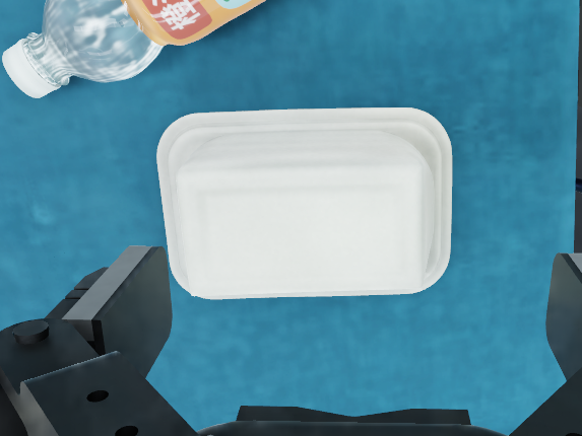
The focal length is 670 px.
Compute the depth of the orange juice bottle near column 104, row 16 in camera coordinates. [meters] Approximately 0.354 m
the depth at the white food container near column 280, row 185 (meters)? Approximately 0.382 m
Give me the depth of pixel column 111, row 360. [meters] Approximately 0.091 m
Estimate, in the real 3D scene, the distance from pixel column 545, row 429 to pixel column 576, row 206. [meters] Approximately 1.050 m
